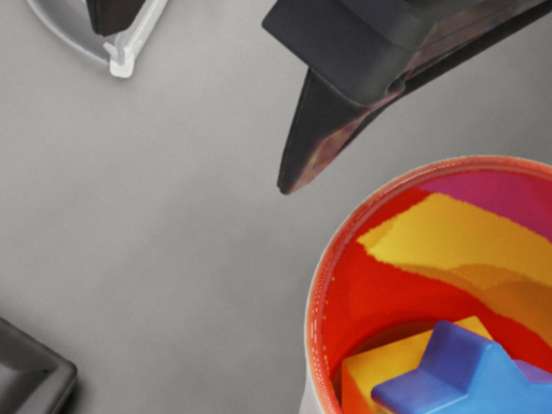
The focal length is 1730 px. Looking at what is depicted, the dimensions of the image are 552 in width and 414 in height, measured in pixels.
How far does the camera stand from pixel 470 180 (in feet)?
1.357

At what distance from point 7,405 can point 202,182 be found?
0.304 feet

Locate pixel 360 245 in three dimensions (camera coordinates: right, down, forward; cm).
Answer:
(2.0, 0.9, 41.1)

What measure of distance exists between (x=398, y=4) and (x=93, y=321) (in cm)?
27.3

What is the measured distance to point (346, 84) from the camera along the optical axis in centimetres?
25.3

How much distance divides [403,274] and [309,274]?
0.199ft

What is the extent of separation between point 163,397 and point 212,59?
0.352 ft

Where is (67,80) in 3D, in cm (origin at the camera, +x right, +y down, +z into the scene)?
(-6.3, -3.8, 52.7)

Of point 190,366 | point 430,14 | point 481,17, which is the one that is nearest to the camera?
point 430,14

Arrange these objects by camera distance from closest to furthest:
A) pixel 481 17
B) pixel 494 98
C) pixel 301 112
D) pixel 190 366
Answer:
pixel 481 17 → pixel 301 112 → pixel 190 366 → pixel 494 98

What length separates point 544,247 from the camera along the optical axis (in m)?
0.436

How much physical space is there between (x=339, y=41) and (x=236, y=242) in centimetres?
26.5

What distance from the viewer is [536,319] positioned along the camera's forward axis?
468 mm

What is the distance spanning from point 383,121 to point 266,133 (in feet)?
0.119

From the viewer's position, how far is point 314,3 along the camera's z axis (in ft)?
0.828

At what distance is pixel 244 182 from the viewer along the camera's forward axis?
20.49 inches

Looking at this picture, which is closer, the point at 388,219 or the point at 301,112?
the point at 301,112

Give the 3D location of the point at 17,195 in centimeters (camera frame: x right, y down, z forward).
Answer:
(-7.6, -0.3, 51.3)

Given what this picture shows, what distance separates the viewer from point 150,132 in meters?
0.524

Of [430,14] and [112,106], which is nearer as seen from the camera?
[430,14]

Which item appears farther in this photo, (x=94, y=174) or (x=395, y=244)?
(x=94, y=174)

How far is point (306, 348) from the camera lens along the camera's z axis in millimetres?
392

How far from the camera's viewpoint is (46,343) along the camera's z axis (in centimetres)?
49.9
